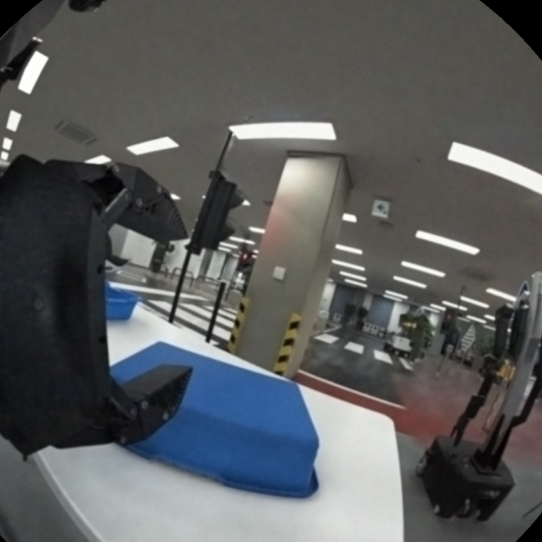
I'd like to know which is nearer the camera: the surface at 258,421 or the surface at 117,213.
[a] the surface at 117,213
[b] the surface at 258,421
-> a
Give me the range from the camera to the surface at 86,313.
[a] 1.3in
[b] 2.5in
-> b
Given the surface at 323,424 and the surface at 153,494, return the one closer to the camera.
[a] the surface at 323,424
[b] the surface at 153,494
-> b
